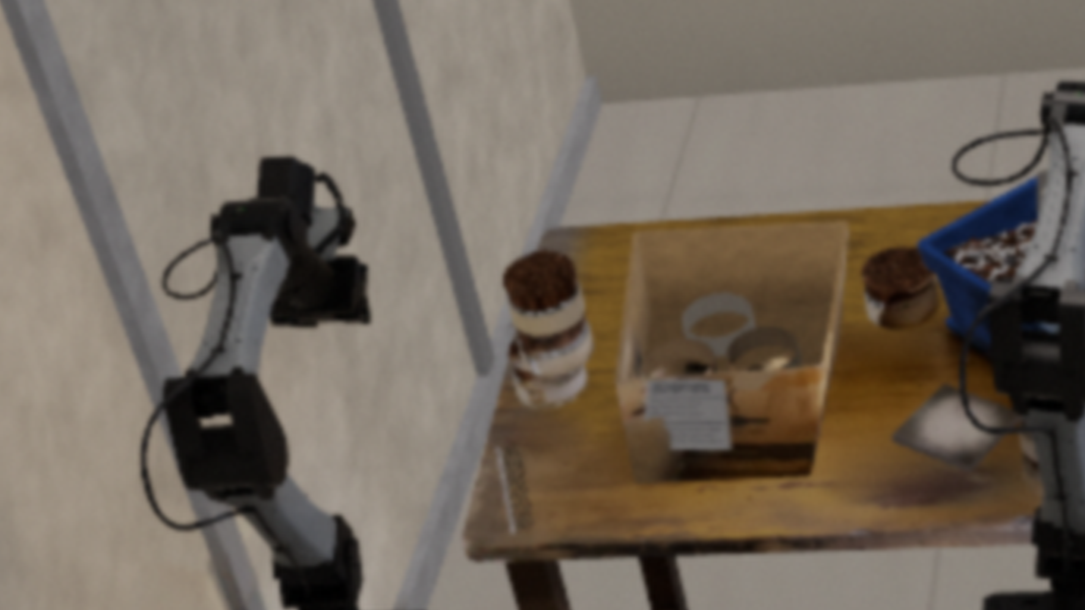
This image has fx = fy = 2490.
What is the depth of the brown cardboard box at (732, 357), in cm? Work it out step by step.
Physical span ~ 31.0 cm
Edge pixels: (732, 227), (732, 480)
Span in the image = 480 - 227 = 253 px
Depth = focal length * physical span / span in the image = 2490 * 31.0 / 253 = 305.1 cm
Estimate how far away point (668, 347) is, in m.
2.942
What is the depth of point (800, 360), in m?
2.894
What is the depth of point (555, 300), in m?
2.898
